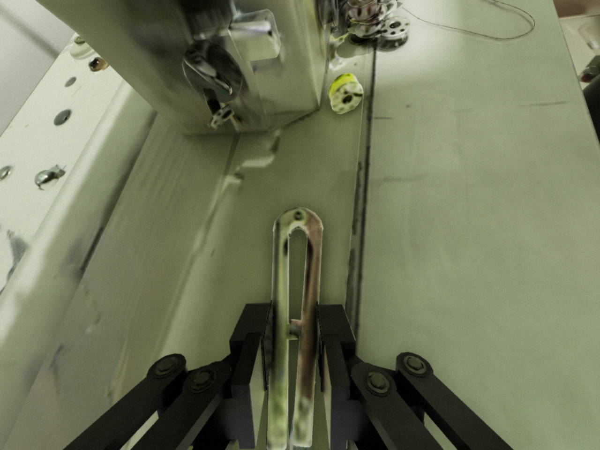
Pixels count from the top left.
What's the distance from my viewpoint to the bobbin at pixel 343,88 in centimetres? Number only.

12.5

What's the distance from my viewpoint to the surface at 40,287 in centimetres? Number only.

15.1

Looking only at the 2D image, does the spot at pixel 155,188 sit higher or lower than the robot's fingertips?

higher

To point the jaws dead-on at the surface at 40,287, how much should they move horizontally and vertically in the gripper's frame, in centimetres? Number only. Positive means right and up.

(-18.4, -2.9)

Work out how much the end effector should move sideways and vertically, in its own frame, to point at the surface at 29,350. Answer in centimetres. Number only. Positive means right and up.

(-17.1, -6.0)

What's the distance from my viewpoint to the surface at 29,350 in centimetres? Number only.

13.5

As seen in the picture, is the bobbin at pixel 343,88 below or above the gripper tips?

above

